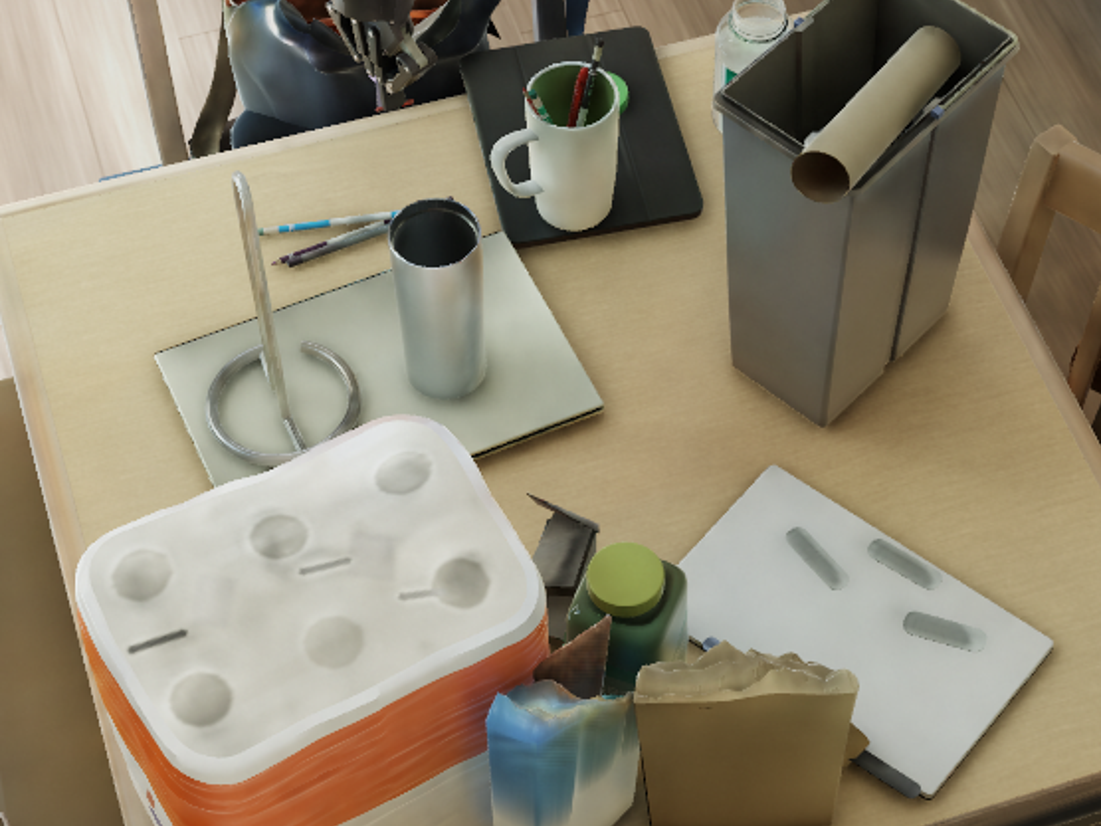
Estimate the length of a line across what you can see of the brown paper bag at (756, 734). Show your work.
Real size ≈ 16.5 cm
Edge pixels: (639, 747), (854, 725)
Size in pixels = √((854 − 639)² + (747 − 725)²) = 216 px
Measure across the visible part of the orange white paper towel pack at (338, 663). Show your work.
Real size ≈ 35.0 cm
Edge pixels: (128, 769), (534, 566)
Size in pixels = √((534 − 128)² + (769 − 566)²) = 454 px
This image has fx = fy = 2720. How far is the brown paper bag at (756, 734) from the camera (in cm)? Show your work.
Distance = focal length × real size ÷ size in pixels = 2720 × 16.5 ÷ 216 = 207.8 cm
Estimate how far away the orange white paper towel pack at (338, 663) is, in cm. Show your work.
Distance = focal length × real size ÷ size in pixels = 2720 × 35.0 ÷ 454 = 209.7 cm
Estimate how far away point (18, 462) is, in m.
2.520
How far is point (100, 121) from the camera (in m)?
3.711
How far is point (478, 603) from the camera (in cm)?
199.2
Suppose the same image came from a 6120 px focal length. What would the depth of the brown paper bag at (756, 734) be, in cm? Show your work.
Distance = focal length × real size ÷ size in pixels = 6120 × 16.5 ÷ 216 = 467.5 cm
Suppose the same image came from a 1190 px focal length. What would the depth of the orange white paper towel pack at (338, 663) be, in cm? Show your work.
Distance = focal length × real size ÷ size in pixels = 1190 × 35.0 ÷ 454 = 91.7 cm
